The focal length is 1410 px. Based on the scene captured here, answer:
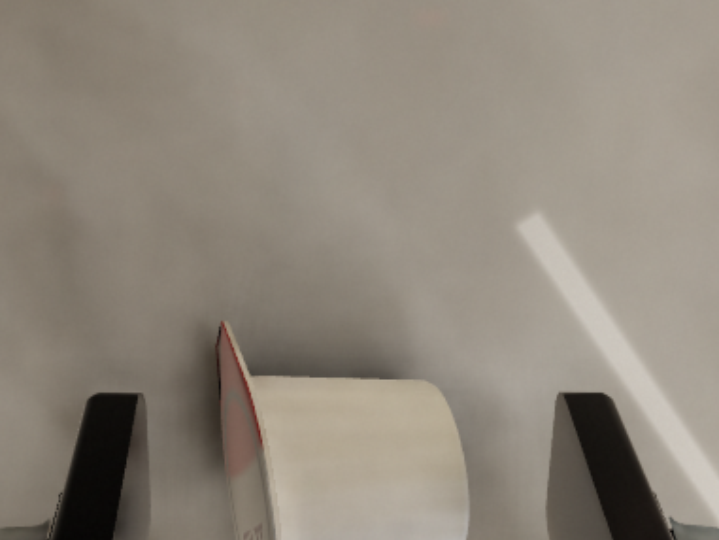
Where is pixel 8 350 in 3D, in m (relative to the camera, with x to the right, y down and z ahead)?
(-0.050, 0.011, 0.200)

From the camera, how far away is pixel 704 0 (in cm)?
18.5

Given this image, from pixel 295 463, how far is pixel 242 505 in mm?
21

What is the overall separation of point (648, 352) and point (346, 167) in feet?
0.173

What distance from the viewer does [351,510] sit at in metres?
0.180

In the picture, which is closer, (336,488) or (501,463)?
(336,488)

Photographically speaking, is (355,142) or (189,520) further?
(189,520)

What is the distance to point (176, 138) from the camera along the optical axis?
7.40 inches

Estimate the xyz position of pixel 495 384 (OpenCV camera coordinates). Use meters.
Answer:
(0.020, 0.017, 0.207)

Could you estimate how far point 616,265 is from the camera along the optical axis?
0.200 meters

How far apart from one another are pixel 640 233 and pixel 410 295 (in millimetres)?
33

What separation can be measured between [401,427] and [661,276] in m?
0.045

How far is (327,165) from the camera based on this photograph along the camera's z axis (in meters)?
0.191

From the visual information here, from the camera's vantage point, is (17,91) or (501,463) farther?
(501,463)

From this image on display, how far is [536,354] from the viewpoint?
0.674ft

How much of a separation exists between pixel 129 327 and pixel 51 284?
0.041 ft

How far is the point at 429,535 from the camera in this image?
0.610 feet

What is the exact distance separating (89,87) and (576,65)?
6.4 cm

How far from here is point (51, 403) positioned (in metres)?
0.204

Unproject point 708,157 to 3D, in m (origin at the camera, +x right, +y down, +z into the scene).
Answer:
(0.047, -0.015, 0.194)

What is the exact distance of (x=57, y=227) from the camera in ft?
0.631
